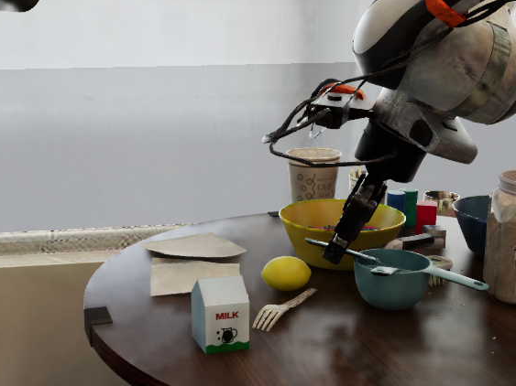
**gripper aperture needed for the yellow lemon at 300,272, in cm? Number only.**
4.4

**Work out how long the yellow lemon at 300,272 is. Report lengths in cm. Number only.**
6.4

**The beige fork at 279,308 from the light blue milk carton at 217,326, distance, in cm? Number only.**
11.8

**Distance, the yellow lemon at 300,272 to the large teal measuring cup at 388,292, in cm? Number only.**
11.9

